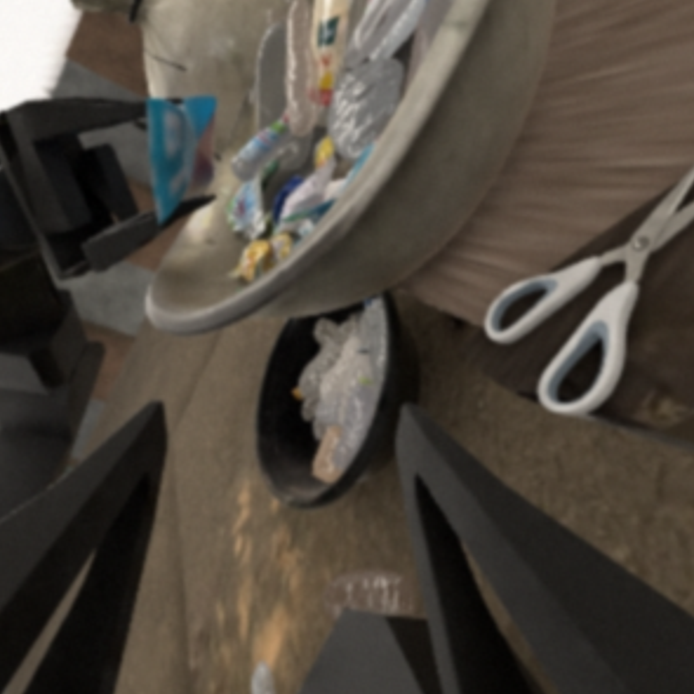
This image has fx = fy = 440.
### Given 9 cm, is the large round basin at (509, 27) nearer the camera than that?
no

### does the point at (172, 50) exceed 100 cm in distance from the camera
no

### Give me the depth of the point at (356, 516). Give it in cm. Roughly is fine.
Its depth is about 113 cm.

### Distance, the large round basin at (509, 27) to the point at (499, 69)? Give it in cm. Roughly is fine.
They're about 2 cm apart.

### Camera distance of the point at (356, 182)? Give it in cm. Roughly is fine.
It's about 20 cm away.

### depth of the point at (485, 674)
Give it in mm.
Roughly 93 mm.

